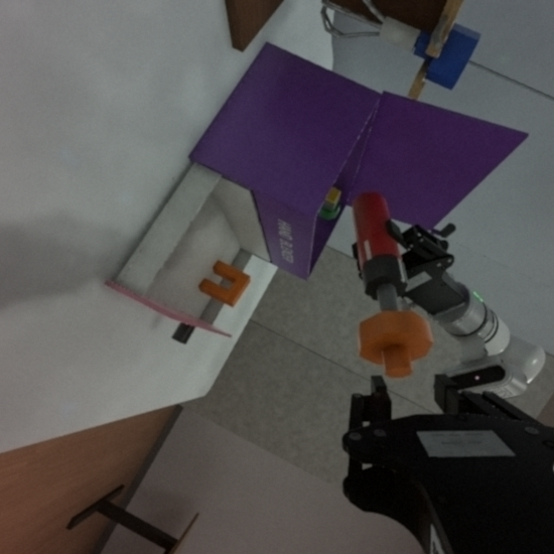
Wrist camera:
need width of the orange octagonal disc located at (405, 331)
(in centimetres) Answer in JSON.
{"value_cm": 5.1}

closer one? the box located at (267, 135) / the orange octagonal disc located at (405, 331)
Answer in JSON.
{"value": "orange octagonal disc"}

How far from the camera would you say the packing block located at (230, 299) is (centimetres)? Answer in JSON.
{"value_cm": 38.4}

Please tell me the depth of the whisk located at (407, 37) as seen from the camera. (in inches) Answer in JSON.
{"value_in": 9.2}

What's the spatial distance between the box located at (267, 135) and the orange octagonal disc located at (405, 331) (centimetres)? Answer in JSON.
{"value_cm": 20.2}

